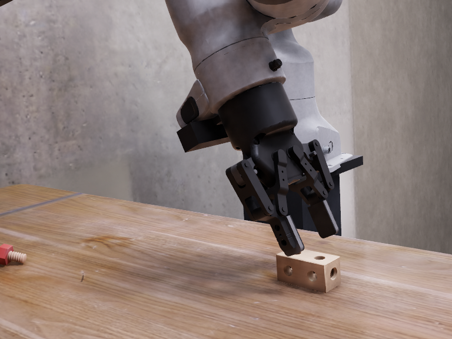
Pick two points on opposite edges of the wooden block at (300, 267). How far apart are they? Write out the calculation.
Physical span ≈ 6.8 cm
Opposite edges: (276, 263), (340, 276)
Span in pixels = √((340 - 276)² + (276 - 263)²) = 65 px
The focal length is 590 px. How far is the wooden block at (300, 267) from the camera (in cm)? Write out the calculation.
Distance = focal length × physical span / span in pixels = 590 × 6.8 / 65 = 61.7 cm
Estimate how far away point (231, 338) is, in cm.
50.9
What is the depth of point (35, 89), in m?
1.28
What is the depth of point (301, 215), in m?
1.09
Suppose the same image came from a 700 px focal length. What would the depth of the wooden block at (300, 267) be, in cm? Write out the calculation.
Distance = focal length × physical span / span in pixels = 700 × 6.8 / 65 = 73.2 cm
